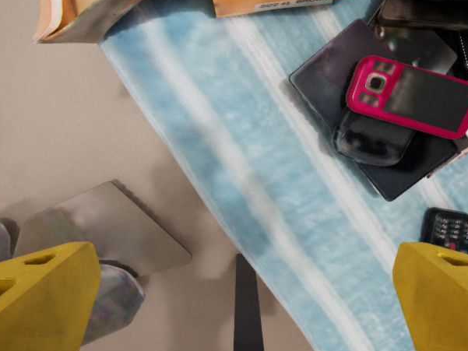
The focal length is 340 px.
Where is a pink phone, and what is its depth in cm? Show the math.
Position in the image: (418, 99)
Edge pixels: (407, 126), (423, 68)
Size in pixels = sqrt((423 - 407)^2 + (126 - 68)^2) = 60 px
Real size ≈ 5.0 cm
Depth = focal length * real size / size in pixels = 340 * 5.0 / 60 = 28.3 cm
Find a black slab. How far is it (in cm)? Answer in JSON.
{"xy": [463, 19], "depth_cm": 29.3}
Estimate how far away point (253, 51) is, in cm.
34.5
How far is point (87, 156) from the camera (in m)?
0.830
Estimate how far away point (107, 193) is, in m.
0.740
